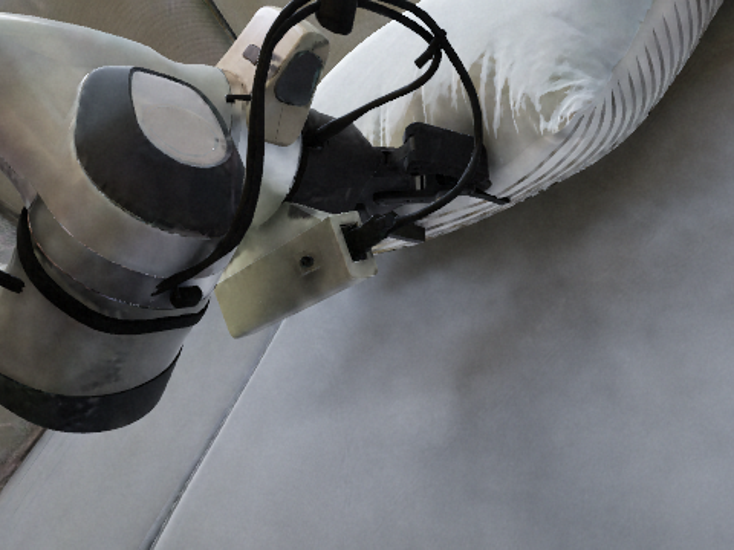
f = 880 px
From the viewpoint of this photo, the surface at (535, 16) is 530 mm away.
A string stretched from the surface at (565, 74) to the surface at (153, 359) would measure 275 mm.
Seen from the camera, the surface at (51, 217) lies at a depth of 399 mm.
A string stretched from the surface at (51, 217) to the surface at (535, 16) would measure 306 mm.
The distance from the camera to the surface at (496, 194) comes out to 602 mm.
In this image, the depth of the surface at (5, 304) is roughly 433 mm.
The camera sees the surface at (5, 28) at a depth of 431 mm.
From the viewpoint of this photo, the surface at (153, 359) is 444 mm away.
